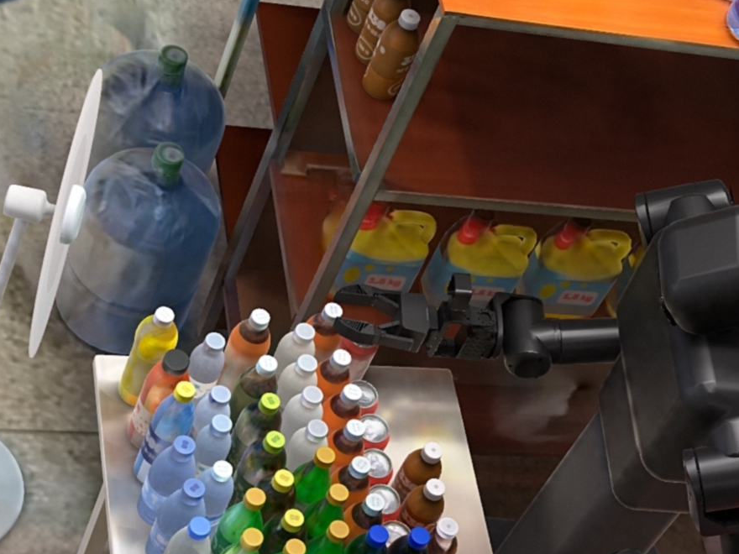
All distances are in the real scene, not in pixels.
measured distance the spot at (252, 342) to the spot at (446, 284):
0.44 meters.
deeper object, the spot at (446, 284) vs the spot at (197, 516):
The spot at (446, 284).
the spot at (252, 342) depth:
2.87 meters.
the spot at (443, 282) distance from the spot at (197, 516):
0.74 meters.
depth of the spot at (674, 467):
2.56 meters.
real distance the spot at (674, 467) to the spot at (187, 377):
0.75 meters.
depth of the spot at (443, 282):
3.16 meters.
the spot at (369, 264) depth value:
3.10 meters.
